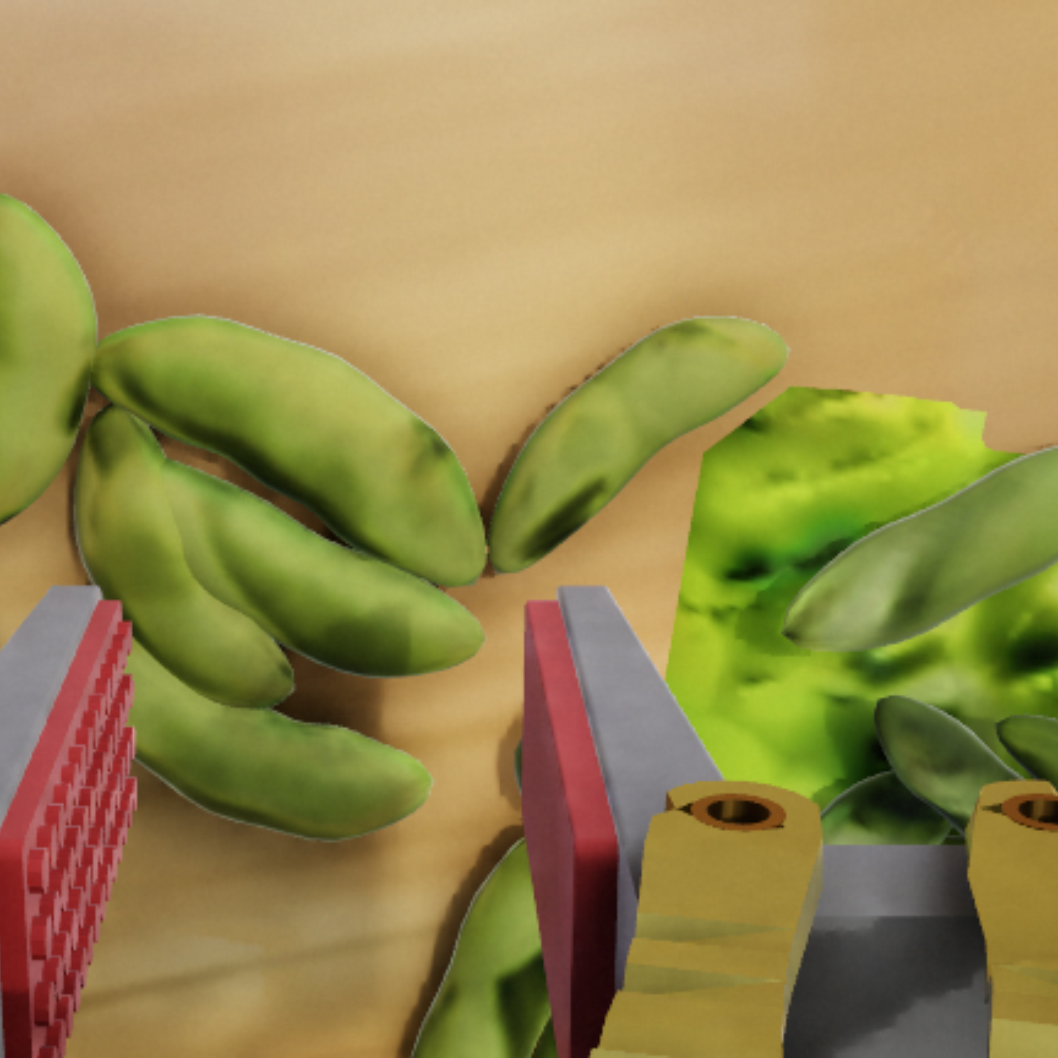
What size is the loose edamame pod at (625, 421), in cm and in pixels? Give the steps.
Physical size ≈ 3.8 cm
Opposite edges: (489, 528), (755, 321)
Apparent size = √((755 − 489)² + (528 − 321)²) = 337 px
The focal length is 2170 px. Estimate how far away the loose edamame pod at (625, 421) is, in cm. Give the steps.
Depth = focal length × physical size / apparent size = 2170 × 3.8 / 337 = 24.5 cm
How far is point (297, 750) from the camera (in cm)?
25.4
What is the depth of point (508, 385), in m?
0.248
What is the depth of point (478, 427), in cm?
24.9
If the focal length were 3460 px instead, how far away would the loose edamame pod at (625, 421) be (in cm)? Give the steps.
Depth = focal length × physical size / apparent size = 3460 × 3.8 / 337 = 39.0 cm
